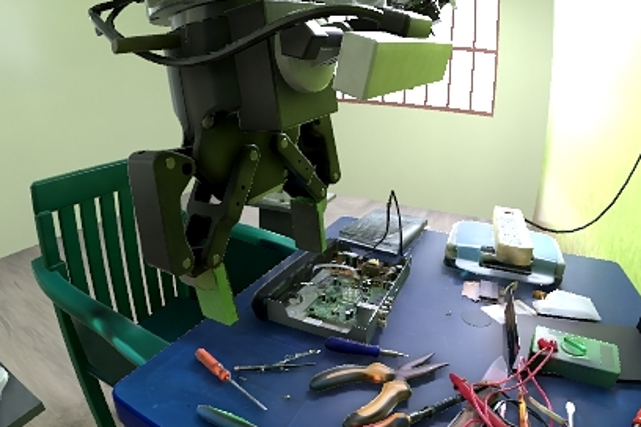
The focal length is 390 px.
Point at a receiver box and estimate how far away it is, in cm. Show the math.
Position in the image: (336, 291)
Edge pixels: (276, 274), (393, 302)
Size in pixels = sqrt((393 - 276)^2 + (302 - 274)^2) = 120 px
Physical size: about 18.1 cm
Depth = focal length * physical size / size in pixels = 390 * 18.1 / 120 = 58.8 cm
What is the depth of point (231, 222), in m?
0.192
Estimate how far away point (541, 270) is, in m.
0.638
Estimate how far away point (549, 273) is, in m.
0.629
